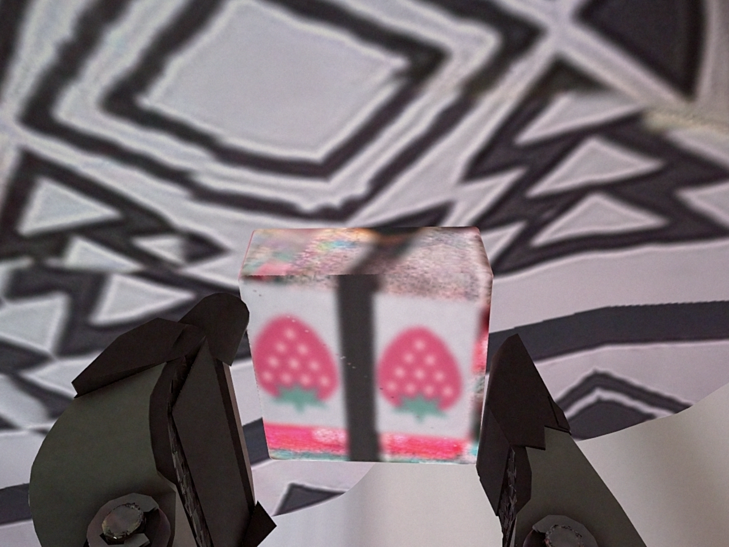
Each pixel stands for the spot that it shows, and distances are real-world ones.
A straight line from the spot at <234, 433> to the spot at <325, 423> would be 3cm long.
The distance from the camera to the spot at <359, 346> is 12cm.
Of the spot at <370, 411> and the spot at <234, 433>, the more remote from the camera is the spot at <370, 411>.
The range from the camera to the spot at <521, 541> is 8cm.
